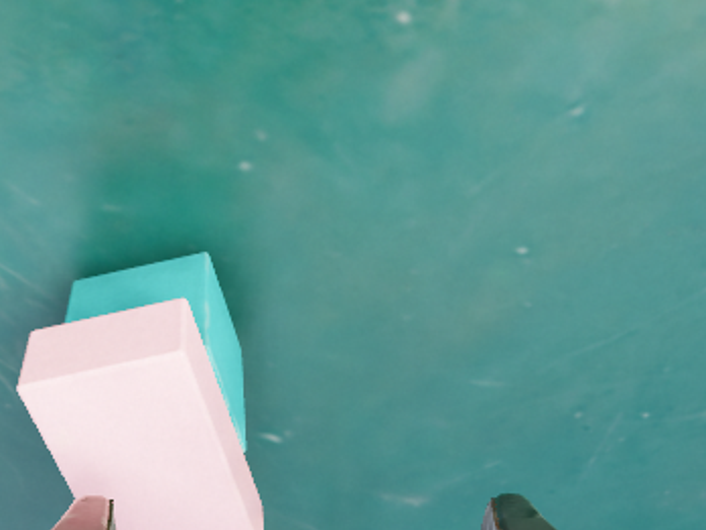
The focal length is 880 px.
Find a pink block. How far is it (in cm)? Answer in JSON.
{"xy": [149, 368], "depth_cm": 14.2}
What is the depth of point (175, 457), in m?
0.154
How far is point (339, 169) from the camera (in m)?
0.177
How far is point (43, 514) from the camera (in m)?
0.226
